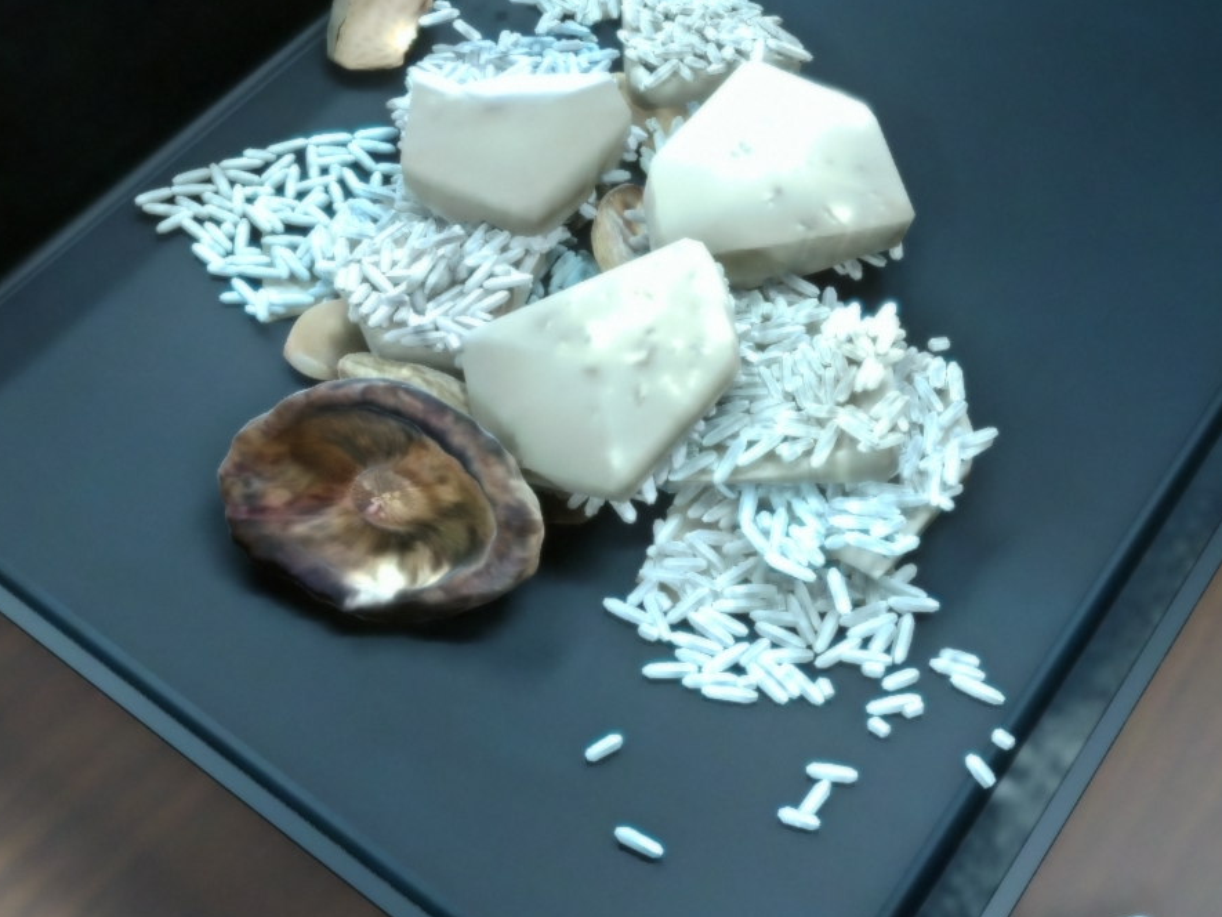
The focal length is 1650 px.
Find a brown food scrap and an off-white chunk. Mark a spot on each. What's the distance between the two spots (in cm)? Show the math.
Brown food scrap: at (308, 475), depth ≈ 23.3 cm
Off-white chunk: at (485, 169), depth ≈ 25.0 cm
Offset in the image plane ≈ 5.2 cm
Depth offset = 25.0 − 23.3 = 1.7 cm
Straight-line distance = √(offset in the image plane² + depth offset²) = √(5.2² + 1.7²) = 5.5 cm
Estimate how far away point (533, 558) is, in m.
0.218
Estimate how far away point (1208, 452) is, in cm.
24.0
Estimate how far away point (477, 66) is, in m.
0.280
